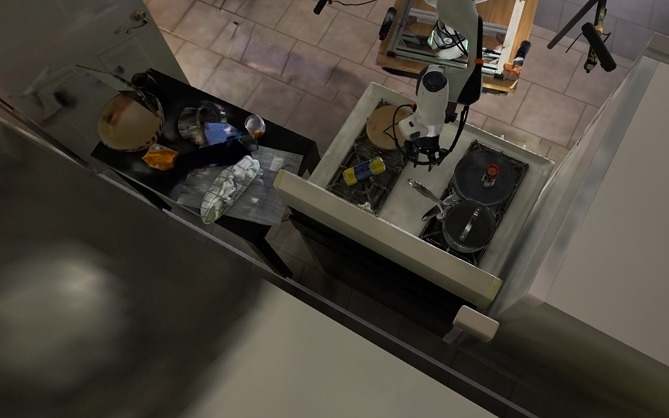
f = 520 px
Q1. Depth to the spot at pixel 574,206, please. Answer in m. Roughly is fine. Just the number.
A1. 1.2

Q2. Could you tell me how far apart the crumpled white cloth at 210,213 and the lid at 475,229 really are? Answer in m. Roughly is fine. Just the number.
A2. 1.0

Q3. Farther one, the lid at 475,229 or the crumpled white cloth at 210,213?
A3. crumpled white cloth

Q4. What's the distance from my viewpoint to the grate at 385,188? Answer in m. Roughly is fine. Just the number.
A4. 1.9

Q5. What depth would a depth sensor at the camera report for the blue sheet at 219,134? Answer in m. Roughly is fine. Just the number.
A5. 2.2

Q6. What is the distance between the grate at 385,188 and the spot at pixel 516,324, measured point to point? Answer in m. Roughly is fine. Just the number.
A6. 0.7

